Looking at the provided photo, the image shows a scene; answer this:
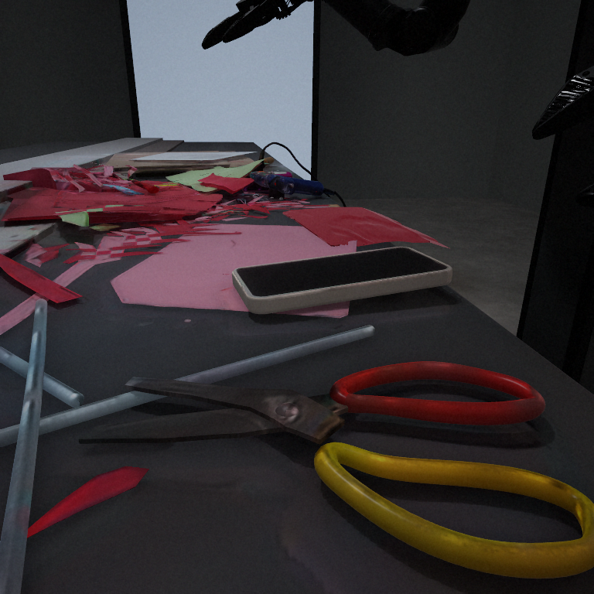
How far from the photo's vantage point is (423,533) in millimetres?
149

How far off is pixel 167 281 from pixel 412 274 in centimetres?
20.5

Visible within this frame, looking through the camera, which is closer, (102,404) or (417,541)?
(417,541)

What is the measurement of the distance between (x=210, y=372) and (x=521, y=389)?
0.515ft

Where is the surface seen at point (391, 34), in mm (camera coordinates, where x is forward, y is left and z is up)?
(932, -188, 521)

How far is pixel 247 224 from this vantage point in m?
0.623

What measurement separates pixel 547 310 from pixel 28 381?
81.3cm

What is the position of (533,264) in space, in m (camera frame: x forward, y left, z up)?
(0.842, -0.424, 0.058)

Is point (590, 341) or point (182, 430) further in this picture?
point (590, 341)

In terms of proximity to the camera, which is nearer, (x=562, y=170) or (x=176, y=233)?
(x=176, y=233)

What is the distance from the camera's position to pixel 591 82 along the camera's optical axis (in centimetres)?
37.5

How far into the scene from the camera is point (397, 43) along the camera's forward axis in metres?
0.979

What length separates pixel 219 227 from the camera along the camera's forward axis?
607 millimetres

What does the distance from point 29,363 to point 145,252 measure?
0.863ft

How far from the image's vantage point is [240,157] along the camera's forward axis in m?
1.339

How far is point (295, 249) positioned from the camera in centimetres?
50.5

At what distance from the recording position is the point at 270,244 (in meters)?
0.526
